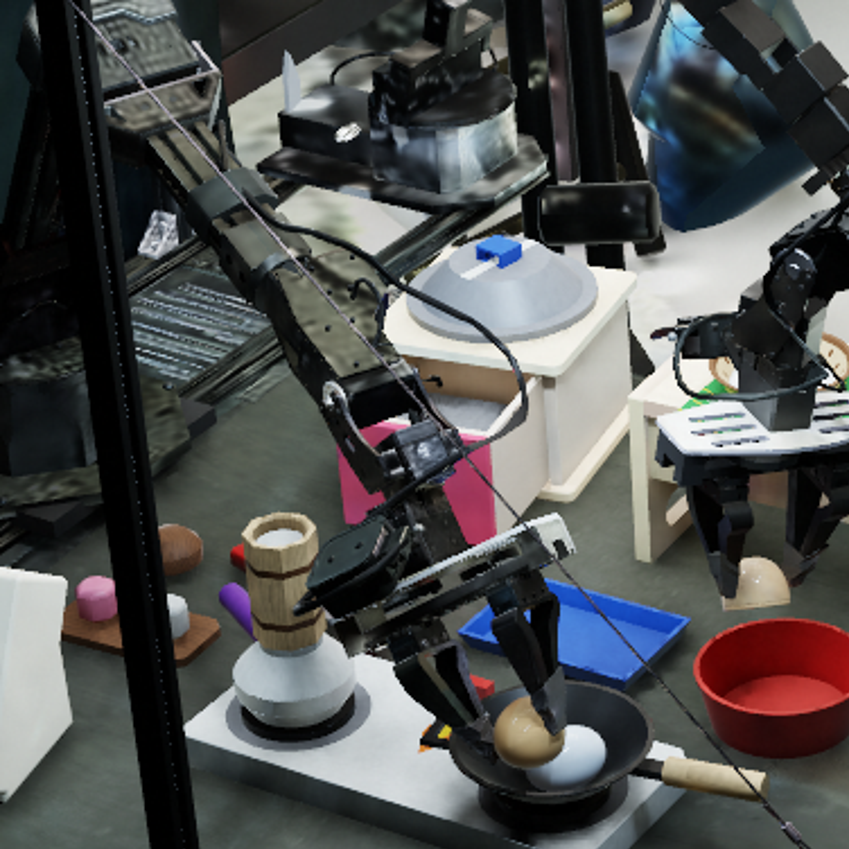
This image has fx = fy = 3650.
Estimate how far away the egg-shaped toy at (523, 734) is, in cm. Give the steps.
Real size ≈ 4.1 cm
Edge pixels: (501, 715), (553, 760)
Size in the image = √((553 - 501)² + (760 - 715)²) = 69 px
Distance from the camera = focal length · real size / size in the image = 3650 · 4.1 / 69 = 216.9 cm
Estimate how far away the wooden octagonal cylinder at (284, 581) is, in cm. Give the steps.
Real size ≈ 8.5 cm
Edge pixels: (277, 512), (292, 650)
Size in the image = √((292 - 277)² + (650 - 512)²) = 139 px
Distance from the camera = focal length · real size / size in the image = 3650 · 8.5 / 139 = 223.2 cm
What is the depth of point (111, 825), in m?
2.240
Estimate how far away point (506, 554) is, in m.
2.119
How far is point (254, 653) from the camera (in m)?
2.271
